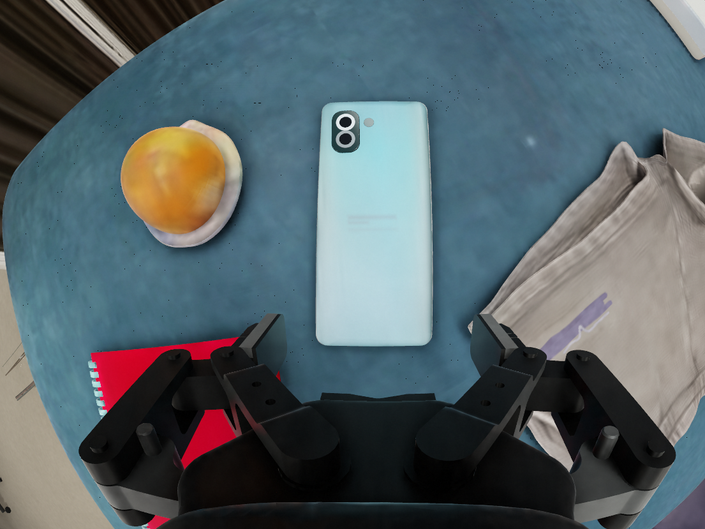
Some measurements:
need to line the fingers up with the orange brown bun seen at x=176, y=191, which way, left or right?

Left.

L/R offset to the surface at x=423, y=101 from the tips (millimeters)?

Right by 31 millimeters.

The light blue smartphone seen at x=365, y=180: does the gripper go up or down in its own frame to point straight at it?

Up.

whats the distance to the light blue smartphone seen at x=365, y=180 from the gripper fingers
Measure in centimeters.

9.8 centimeters.

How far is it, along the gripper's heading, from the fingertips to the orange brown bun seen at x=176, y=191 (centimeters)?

3.0 centimeters.

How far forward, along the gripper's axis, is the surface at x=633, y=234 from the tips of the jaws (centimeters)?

5.9 centimeters.

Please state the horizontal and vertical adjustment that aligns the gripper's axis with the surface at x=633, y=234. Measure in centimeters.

Right by 19.3 centimeters; up by 3.9 centimeters.

